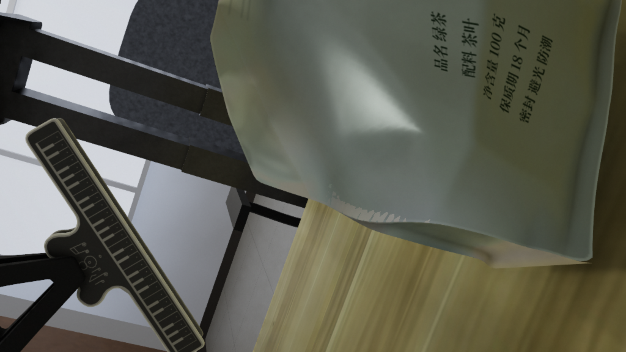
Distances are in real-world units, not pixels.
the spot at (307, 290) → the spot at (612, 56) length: 497 mm
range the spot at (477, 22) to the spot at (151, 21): 1644 mm
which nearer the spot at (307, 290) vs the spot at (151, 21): the spot at (307, 290)
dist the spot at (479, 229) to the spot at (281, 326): 553 mm
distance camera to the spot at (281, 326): 784 mm
